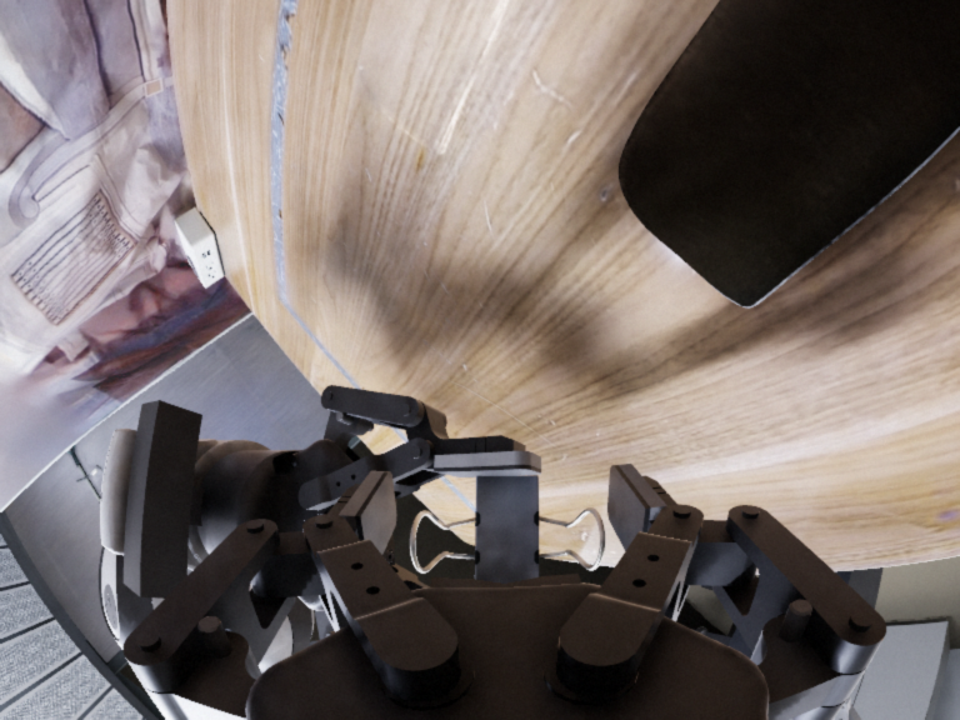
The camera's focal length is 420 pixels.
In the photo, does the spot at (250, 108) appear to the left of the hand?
Yes.

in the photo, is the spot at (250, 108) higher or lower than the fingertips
Higher.

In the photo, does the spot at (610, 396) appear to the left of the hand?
No.

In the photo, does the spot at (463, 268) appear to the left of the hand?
Yes.

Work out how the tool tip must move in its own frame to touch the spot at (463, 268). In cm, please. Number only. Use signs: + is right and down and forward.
-2.0, -8.7, 9.3

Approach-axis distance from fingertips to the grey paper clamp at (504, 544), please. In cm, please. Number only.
0.5

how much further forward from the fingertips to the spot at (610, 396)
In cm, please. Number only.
7.4

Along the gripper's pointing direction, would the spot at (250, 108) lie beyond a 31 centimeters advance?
No.

